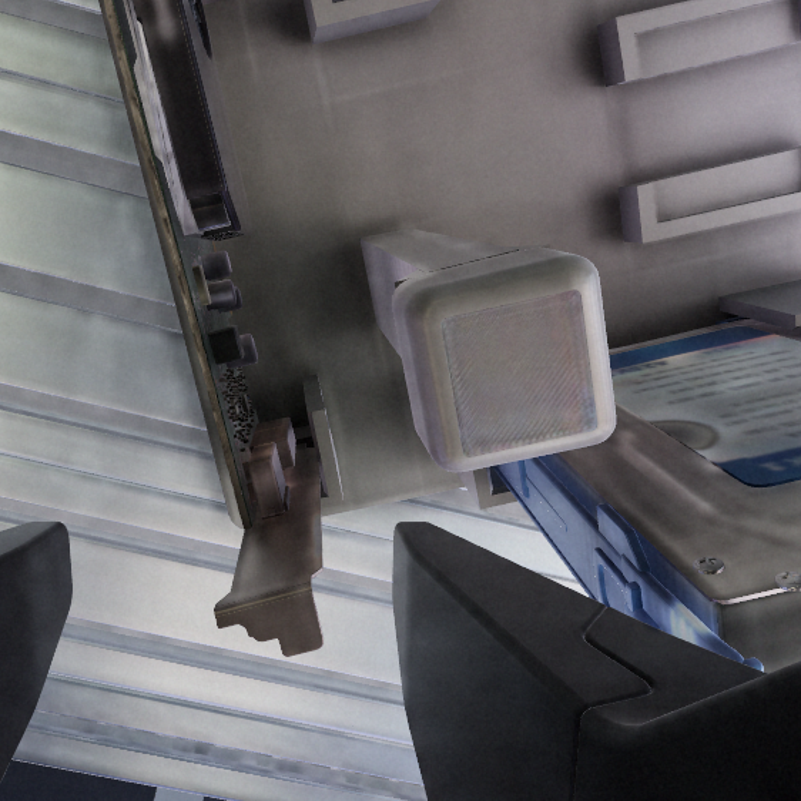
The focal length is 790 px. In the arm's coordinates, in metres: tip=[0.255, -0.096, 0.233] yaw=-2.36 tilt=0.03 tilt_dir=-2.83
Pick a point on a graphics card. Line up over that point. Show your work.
Graphics card: pixel (167, 126)
Where the gripper would land: (268, 337)
Gap right in the image ≈ -0.019 m
Gap up in the image ≈ 0.059 m
Image right, in the arm's axes = (cos(yaw), sin(yaw)) = (cos(-2.36), sin(-2.36)) = (-0.710, -0.704)
Image up, in the arm's axes = (-sin(yaw), cos(yaw)) = (0.704, -0.710)
Move = gap right · image right + gap up · image up = -0.019 · (-0.710, -0.704) + 0.059 · (0.704, -0.710) = (0.055, -0.029) m
Goal = tip + move = (0.255, -0.096) + (0.055, -0.029) = (0.310, -0.125) m
Distance to move = √(0.055² + (-0.029)²) = 0.062 m
Lined up already (within 0.02 m)? 0.062 ≥ 0.02, so no
